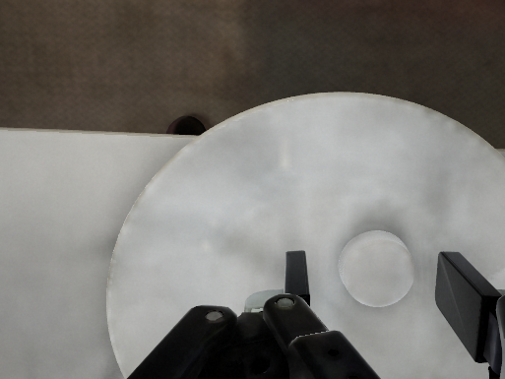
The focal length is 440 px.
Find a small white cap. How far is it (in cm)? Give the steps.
Pixel: (363, 269)
Endpoints: (359, 234), (393, 303)
Apparent size = √((393 − 359)² + (303 − 234)²) = 77 px
True size ≈ 3.0 cm
Distance from the camera = focal length × true size / apparent size = 440 × 3.0 / 77 = 17.1 cm
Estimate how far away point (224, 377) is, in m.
0.114
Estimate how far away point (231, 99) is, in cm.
89.8
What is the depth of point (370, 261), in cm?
16.9
